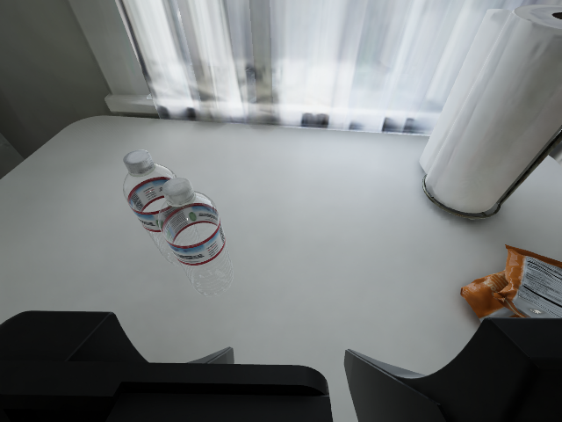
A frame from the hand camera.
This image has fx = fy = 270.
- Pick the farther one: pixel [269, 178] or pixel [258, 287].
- Pixel [269, 178]
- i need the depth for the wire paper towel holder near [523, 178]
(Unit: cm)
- Approx. 43.7 centimetres
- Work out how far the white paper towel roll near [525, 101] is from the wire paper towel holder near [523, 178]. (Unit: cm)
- Approx. 16.1 centimetres
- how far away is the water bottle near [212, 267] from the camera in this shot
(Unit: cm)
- Approx. 32.7 centimetres
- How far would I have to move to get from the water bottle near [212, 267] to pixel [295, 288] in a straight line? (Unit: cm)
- Approx. 13.6 centimetres
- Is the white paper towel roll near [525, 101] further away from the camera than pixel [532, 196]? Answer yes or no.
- No
